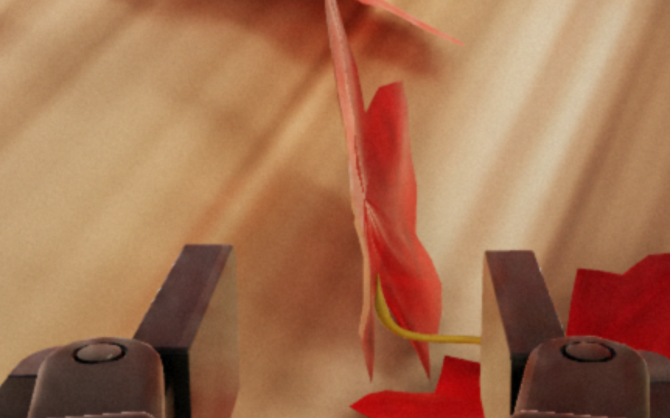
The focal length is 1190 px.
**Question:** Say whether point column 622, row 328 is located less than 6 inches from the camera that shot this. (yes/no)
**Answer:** No.

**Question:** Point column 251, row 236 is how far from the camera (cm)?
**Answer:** Around 35.8 centimeters.

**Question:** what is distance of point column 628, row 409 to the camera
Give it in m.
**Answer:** Around 0.103 meters.

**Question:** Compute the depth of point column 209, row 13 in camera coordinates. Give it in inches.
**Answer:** Around 16.5 inches.

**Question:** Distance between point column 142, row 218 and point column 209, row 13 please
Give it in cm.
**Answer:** Around 9.6 centimeters.

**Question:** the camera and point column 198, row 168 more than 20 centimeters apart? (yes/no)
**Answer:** Yes.

